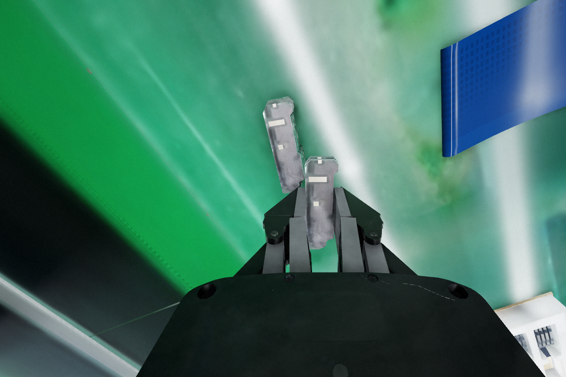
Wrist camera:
Tool tip moves 2.9 cm along its heading. Still short of the blue sheet at pixel (535, 83) afterwards? Yes or no?
Answer: Yes
what's the in-plane offset to the blue sheet at pixel (535, 83) from the tool tip's line
Answer in cm.
Answer: 17.8 cm to the right, 8.0 cm up
